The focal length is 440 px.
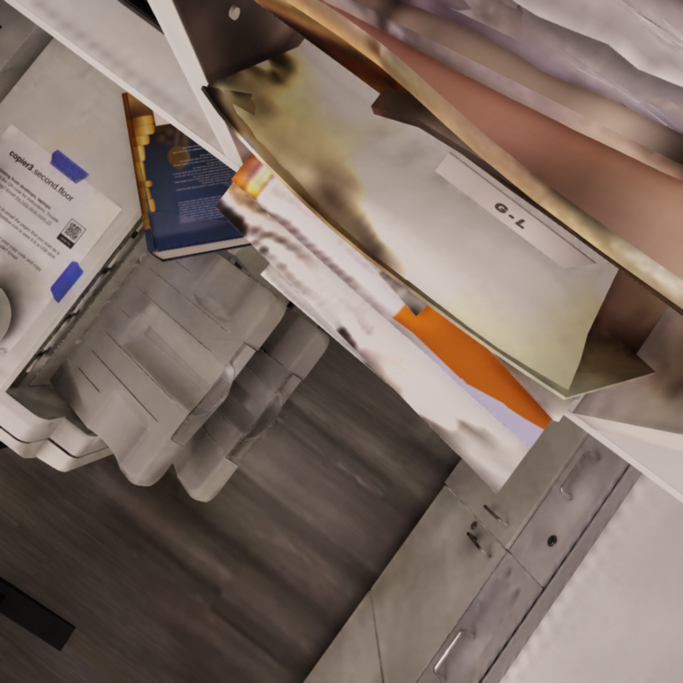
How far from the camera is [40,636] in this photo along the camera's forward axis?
1557 mm

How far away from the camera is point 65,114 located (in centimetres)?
66.2

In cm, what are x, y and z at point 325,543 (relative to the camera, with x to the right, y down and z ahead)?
(-6.0, 73.6, 159.7)

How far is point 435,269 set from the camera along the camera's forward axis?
0.600 ft

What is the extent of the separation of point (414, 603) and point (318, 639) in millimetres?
601

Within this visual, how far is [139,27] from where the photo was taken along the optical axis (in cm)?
25.7

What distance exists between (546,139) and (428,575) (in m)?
1.344

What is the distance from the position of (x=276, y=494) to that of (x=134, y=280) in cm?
109.4

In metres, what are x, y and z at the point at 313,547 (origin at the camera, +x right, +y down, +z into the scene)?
(-0.103, 0.753, 1.596)

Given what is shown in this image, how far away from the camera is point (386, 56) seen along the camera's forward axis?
0.299 ft

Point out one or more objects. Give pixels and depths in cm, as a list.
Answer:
- cabinet door [407,621]: 115.3 cm

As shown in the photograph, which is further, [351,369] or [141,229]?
[351,369]

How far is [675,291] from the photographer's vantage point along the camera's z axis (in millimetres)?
73

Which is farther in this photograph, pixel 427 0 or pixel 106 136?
pixel 106 136

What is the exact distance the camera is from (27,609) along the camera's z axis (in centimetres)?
156.1

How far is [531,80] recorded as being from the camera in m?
0.080

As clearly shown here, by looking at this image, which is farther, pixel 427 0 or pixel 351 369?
pixel 351 369

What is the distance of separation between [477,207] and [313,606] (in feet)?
5.673
